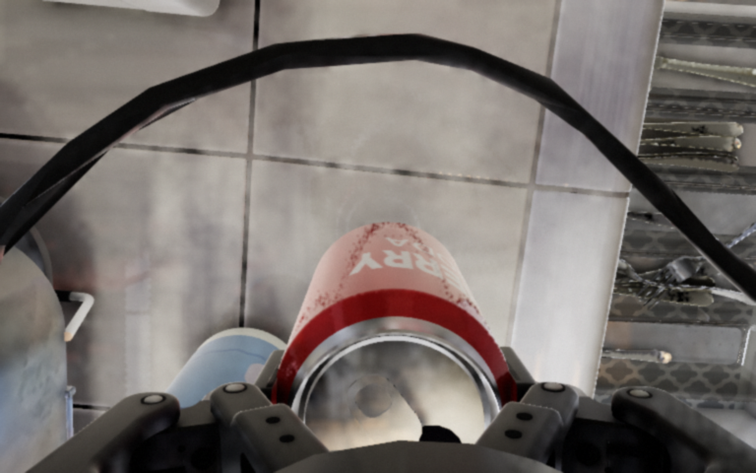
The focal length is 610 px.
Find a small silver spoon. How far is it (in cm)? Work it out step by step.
Position in the image: (624, 353)
Edge pixels: (608, 350), (672, 357)
Size in pixels = √((672 − 608)² + (357 − 350)²) = 64 px
Physical size ≈ 6.3 cm
Distance from the camera = focal length × physical size / size in pixels = 610 × 6.3 / 64 = 60.0 cm
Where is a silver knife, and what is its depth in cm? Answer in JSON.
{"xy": [735, 76], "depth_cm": 53.3}
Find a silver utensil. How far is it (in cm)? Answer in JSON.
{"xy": [624, 265], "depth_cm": 54.7}
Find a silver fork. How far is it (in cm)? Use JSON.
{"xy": [681, 266], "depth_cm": 55.9}
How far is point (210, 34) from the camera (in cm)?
31.4
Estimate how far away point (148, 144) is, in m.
0.33
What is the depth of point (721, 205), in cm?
56.3
